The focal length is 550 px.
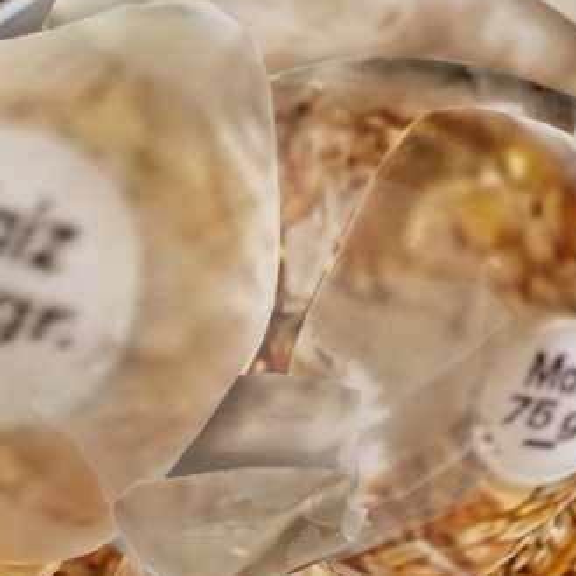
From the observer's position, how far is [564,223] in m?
0.08

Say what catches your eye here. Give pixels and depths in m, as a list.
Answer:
- filled kernel bag [396,307]: 0.047 m

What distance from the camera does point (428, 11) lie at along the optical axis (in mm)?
124

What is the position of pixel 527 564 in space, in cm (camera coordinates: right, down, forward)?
(7.6, 8.1, 14.4)

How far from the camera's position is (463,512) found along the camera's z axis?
0.286 feet

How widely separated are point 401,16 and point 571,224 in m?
0.08

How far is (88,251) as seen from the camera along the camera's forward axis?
0.164 ft

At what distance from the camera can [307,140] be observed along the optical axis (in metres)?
0.14

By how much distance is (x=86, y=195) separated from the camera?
0.05 metres

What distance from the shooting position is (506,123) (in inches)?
3.13

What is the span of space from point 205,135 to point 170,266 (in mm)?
14

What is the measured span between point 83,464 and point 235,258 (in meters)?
0.03

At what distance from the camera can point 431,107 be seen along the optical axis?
14.5 centimetres

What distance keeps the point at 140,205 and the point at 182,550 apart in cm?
4.9

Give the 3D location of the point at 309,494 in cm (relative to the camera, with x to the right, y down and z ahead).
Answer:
(0.3, 2.5, 6.3)
